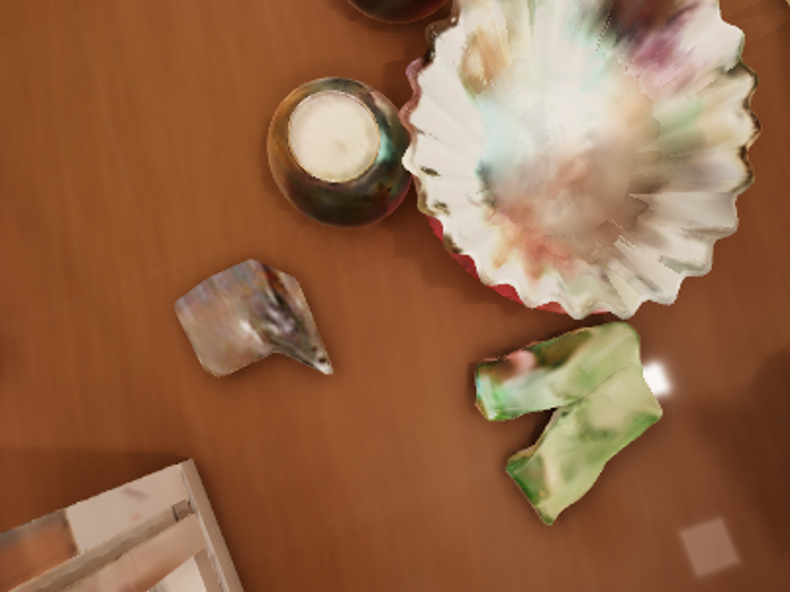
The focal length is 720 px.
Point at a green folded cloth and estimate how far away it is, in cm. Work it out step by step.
Location: (534, 373)
Edges: (547, 341), (595, 481)
Size in pixels = sqrt((595 - 547)^2 + (481 - 341)^2) = 148 px
Physical size ≈ 6.8 cm
Depth = focal length * physical size / size in pixels = 720 * 6.8 / 148 = 33.1 cm
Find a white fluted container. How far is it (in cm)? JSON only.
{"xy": [587, 85], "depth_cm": 35.1}
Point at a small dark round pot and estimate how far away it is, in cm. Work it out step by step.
Location: (351, 206)
Edges: (332, 76), (345, 229)
Size in pixels = sqrt((345 - 332)^2 + (229 - 76)^2) = 154 px
Physical size ≈ 7.0 cm
Depth = focal length * physical size / size in pixels = 720 * 7.0 / 154 = 32.7 cm
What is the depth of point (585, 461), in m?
0.332
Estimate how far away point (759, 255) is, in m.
0.357
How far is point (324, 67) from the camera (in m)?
0.384
